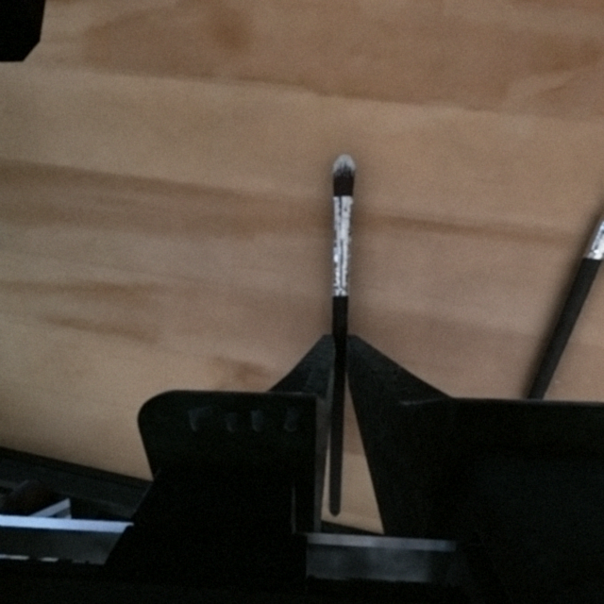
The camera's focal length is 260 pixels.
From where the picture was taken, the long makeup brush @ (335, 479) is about 11.8 cm away.
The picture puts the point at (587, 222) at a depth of 11.3 cm.
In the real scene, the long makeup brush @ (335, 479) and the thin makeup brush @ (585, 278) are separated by 14.0 cm, point to point.
